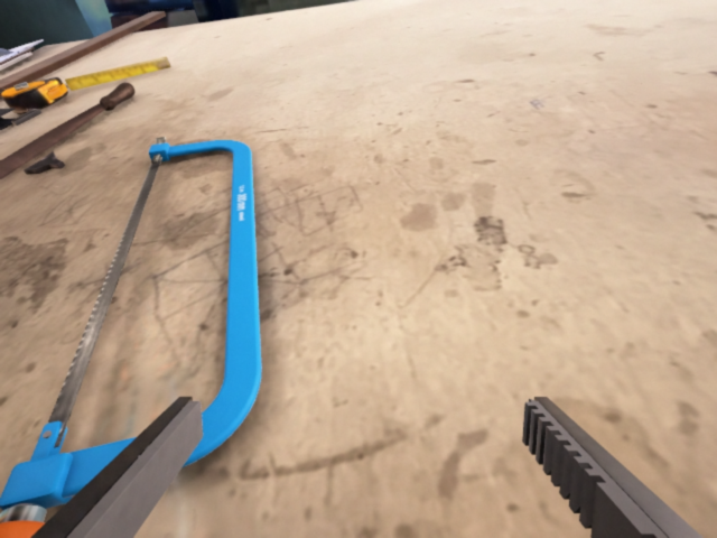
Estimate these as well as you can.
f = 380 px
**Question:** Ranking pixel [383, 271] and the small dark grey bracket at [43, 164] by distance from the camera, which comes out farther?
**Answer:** small dark grey bracket at [43, 164]

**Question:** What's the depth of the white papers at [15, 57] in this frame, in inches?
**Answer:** 35

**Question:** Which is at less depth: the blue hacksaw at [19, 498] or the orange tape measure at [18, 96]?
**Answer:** blue hacksaw

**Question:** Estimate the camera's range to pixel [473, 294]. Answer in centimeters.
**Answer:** 23

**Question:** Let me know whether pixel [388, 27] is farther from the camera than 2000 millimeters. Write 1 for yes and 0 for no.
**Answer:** 0

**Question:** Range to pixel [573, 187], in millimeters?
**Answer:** 300

